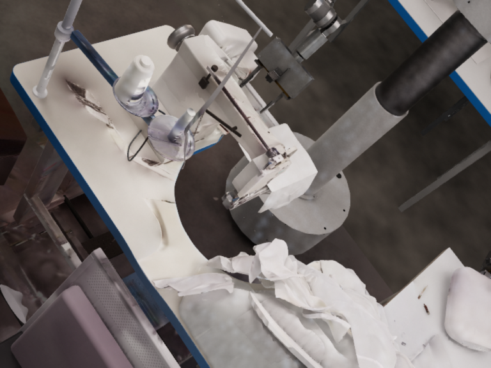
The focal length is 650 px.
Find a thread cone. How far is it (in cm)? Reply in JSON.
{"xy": [129, 94], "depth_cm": 146.9}
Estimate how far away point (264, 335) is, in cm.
145.1
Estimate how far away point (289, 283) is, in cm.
154.5
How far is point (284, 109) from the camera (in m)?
3.351
